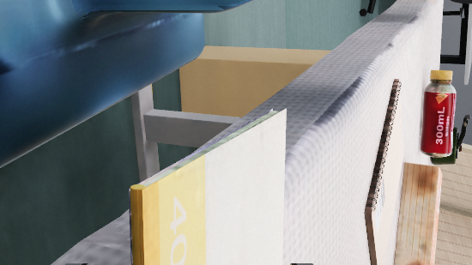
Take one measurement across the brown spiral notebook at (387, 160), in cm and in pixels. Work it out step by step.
True span ≈ 22.1 cm
Opposite edges: (370, 262), (400, 91)
Span in the image = √((400 − 370)² + (262 − 91)²) = 174 px
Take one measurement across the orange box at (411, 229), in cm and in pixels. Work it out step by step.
True span ≈ 5.9 cm
Opposite edges: (397, 228), (436, 232)
Span in the image = √((436 − 397)² + (232 − 228)²) = 39 px
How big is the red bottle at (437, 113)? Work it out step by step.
True span ≈ 14.5 cm
Opposite edges: (435, 156), (440, 79)
Span in the image = √((440 − 435)² + (156 − 79)²) = 77 px
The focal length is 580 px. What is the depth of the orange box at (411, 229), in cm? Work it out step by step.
Distance from the camera = focal length × true span / span in the image = 580 × 5.9 / 39 = 87.7 cm
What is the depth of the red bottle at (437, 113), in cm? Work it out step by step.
Distance from the camera = focal length × true span / span in the image = 580 × 14.5 / 77 = 109.2 cm
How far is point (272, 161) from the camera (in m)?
0.313
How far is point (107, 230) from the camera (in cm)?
31.6
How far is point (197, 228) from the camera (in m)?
0.237
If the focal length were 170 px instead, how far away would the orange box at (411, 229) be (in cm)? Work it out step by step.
Distance from the camera = focal length × true span / span in the image = 170 × 5.9 / 39 = 25.7 cm
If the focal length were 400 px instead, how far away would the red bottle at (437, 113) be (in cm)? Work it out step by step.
Distance from the camera = focal length × true span / span in the image = 400 × 14.5 / 77 = 75.3 cm
